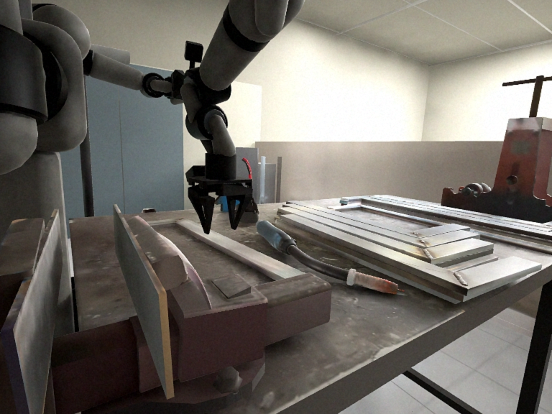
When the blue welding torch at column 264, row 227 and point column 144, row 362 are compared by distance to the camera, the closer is point column 144, row 362.
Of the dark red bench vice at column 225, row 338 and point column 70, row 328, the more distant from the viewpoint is point column 70, row 328.
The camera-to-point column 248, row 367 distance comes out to 24.9 cm.
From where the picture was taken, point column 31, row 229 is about 19.7 cm away.
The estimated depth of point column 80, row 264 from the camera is 47.1 cm.
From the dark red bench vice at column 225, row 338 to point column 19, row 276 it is 14.0 cm.
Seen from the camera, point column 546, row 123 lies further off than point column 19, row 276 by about 72.8 cm.
